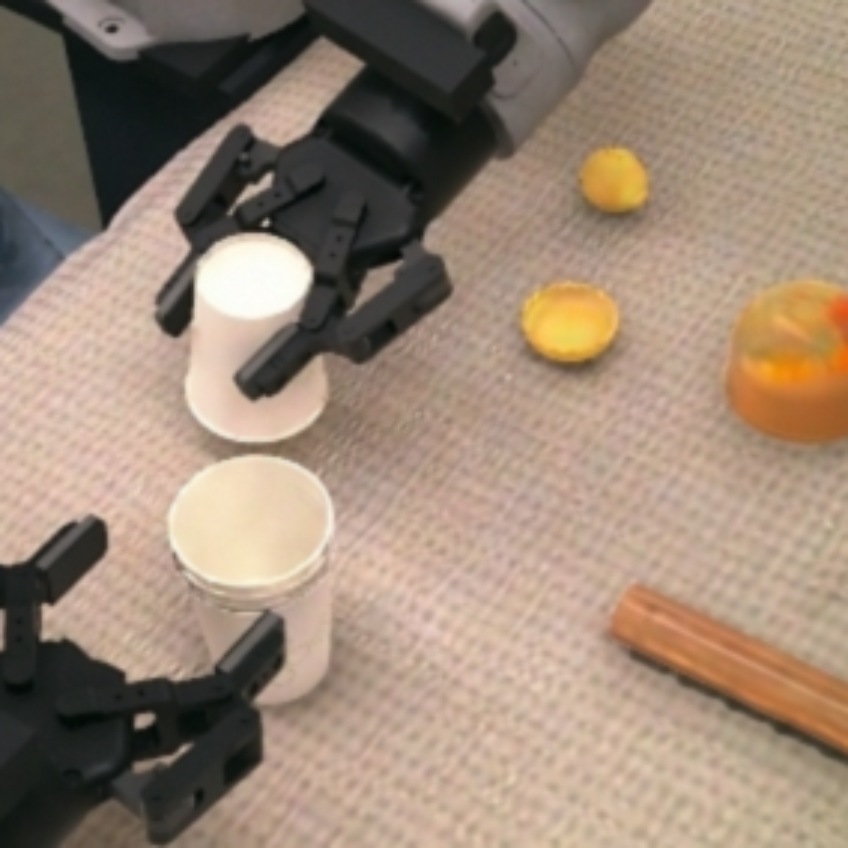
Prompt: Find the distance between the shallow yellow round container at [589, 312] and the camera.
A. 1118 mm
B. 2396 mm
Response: A. 1118 mm

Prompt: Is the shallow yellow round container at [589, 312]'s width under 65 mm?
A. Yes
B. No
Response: A. Yes

